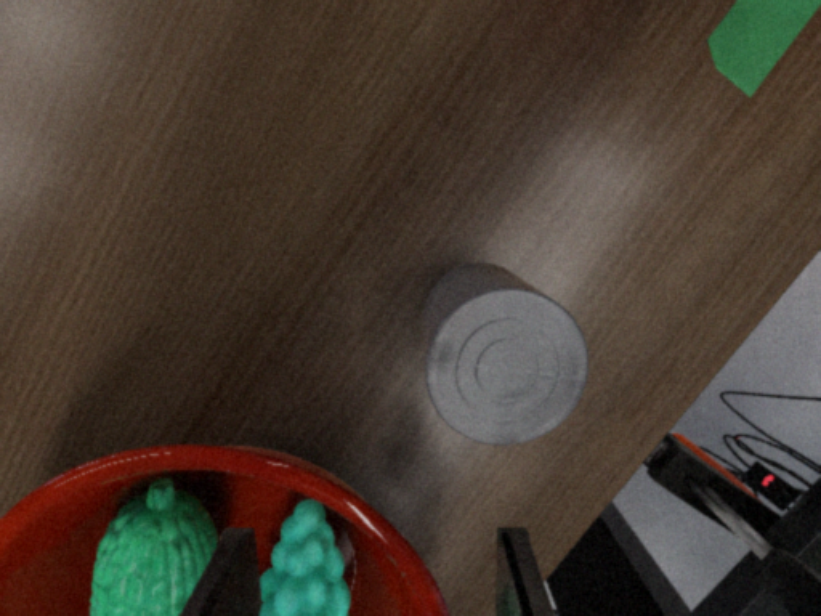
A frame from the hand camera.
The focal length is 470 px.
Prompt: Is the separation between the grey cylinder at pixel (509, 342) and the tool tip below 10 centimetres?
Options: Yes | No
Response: Yes

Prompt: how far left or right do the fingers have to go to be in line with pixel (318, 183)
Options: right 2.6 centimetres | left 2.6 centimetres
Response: left 2.6 centimetres

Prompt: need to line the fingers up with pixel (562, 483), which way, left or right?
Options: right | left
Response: right

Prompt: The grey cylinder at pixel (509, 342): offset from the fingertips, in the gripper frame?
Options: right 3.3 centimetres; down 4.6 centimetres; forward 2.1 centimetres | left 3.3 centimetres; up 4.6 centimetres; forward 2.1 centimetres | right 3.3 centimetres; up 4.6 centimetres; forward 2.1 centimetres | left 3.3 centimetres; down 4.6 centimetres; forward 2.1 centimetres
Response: right 3.3 centimetres; up 4.6 centimetres; forward 2.1 centimetres

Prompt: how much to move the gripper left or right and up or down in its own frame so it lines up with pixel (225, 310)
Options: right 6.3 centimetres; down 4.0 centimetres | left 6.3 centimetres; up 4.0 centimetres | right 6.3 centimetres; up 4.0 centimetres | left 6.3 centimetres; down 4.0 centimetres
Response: left 6.3 centimetres; up 4.0 centimetres

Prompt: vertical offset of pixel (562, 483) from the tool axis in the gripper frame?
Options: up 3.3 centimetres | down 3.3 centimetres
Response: down 3.3 centimetres

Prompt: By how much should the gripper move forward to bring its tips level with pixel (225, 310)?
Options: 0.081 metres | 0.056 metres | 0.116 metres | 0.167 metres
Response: 0.081 metres

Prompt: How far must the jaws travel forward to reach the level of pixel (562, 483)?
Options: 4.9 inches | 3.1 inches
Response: 3.1 inches

